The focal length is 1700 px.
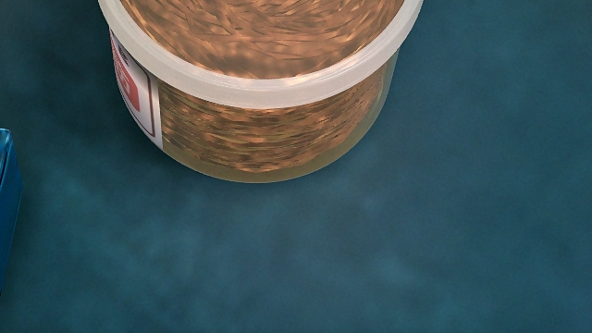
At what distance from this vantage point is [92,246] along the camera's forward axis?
18.05 inches

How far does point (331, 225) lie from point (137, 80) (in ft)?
0.22

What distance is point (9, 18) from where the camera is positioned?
0.48 m

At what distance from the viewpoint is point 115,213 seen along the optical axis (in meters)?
0.46

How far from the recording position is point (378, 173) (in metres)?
0.47

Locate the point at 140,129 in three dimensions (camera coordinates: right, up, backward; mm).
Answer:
(-43, 10, -473)

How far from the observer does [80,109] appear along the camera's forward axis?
47.4cm

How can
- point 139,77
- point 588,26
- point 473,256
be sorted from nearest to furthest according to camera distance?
point 139,77, point 473,256, point 588,26

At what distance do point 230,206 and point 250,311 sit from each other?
0.03 m

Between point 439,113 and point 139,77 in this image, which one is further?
point 439,113

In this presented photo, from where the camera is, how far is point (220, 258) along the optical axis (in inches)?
18.06

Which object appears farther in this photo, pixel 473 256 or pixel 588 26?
pixel 588 26

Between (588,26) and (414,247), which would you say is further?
(588,26)

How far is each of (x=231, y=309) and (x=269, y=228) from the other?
25 mm

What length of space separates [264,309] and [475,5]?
112mm

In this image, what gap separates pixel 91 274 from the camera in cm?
45.5

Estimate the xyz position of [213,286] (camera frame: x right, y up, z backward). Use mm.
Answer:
(-22, -32, -456)

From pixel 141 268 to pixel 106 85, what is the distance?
56 mm

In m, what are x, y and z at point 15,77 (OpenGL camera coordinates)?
(-0.079, 0.025, -0.477)

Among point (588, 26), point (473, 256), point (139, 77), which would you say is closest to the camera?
point (139, 77)

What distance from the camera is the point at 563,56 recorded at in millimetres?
488

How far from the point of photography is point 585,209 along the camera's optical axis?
470mm

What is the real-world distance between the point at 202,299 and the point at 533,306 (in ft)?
0.29
